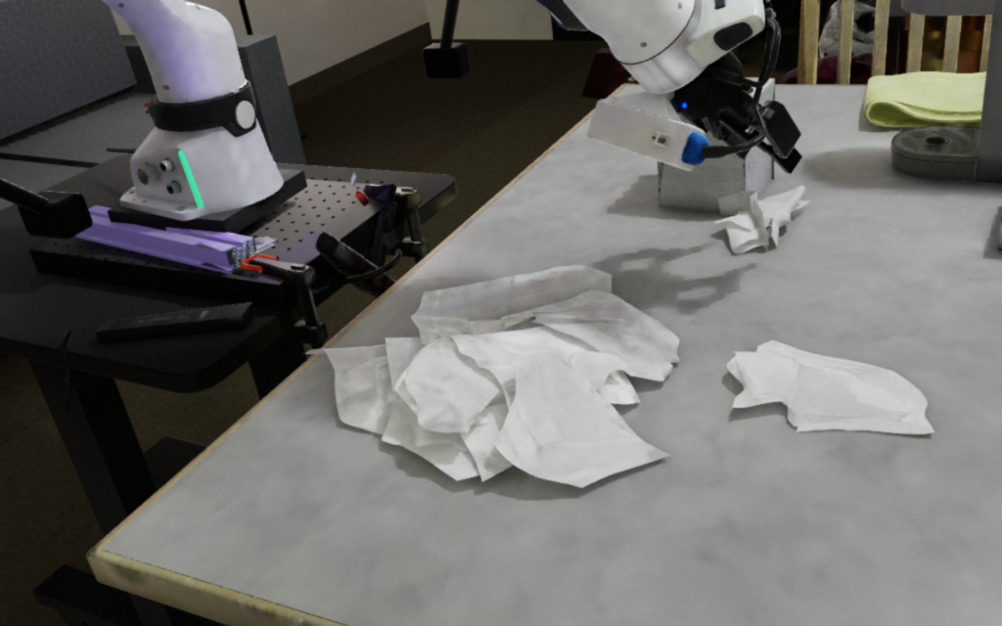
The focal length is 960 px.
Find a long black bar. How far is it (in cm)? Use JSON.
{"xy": [232, 312], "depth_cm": 112.1}
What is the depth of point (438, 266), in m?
1.117
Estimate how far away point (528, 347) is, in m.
0.873
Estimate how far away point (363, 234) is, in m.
1.258
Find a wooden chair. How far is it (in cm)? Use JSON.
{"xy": [805, 51], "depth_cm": 185.7}
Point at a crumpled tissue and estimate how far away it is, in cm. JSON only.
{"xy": [557, 411], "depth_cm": 77.7}
